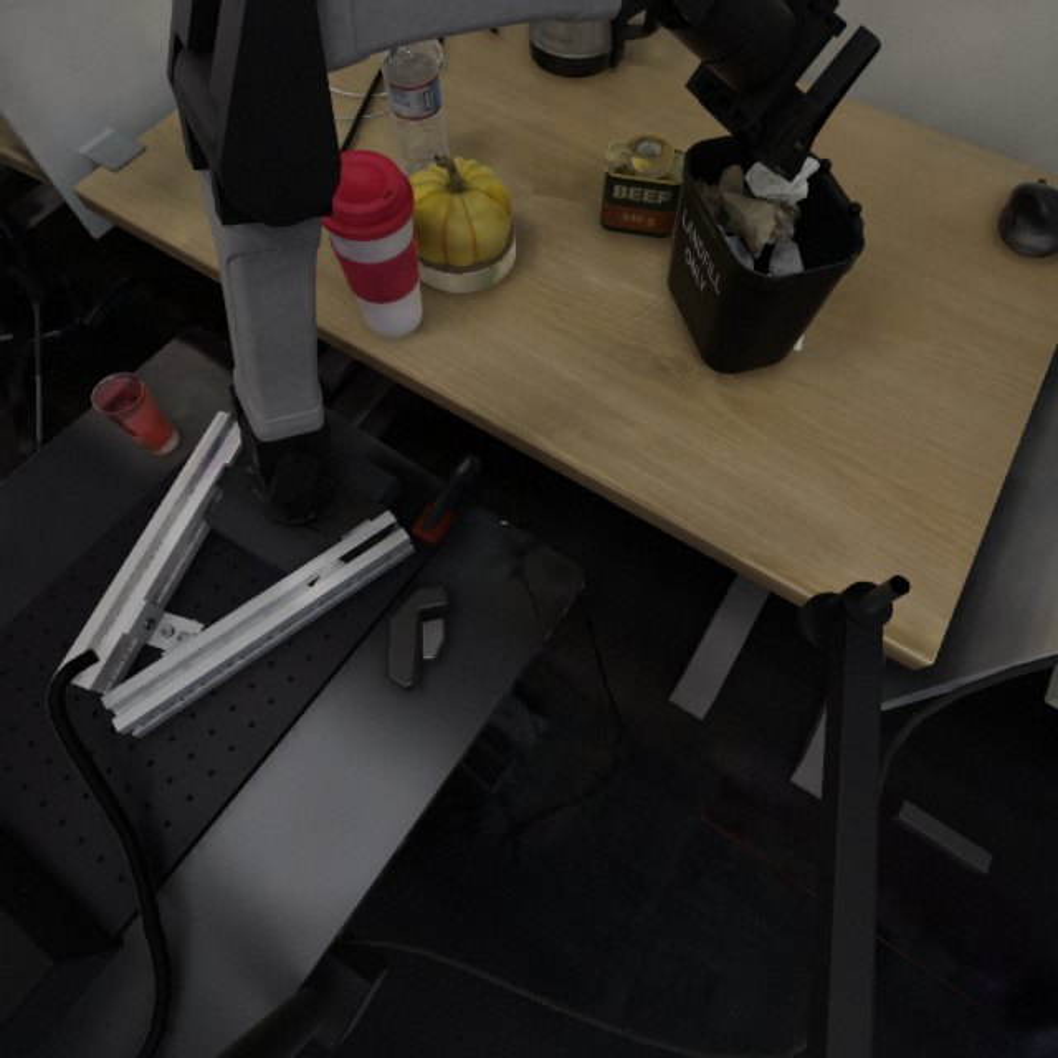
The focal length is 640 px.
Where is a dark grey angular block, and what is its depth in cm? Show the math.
Pixel: (399, 653)
Endpoints: (408, 690), (423, 588)
Apparent size = sqrt((423 - 408)^2 + (690 - 588)^2) = 103 px
Physical size ≈ 10.0 cm
Depth = focal length * physical size / apparent size = 640 * 10.0 / 103 = 62.1 cm
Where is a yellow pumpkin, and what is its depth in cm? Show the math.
Pixel: (460, 200)
Endpoints: (457, 157), (466, 265)
Apparent size = sqrt((466 - 457)^2 + (265 - 157)^2) = 108 px
Physical size ≈ 12.4 cm
Depth = focal length * physical size / apparent size = 640 * 12.4 / 108 = 73.5 cm
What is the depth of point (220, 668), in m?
0.585
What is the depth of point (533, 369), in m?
0.733
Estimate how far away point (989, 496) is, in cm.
66.8
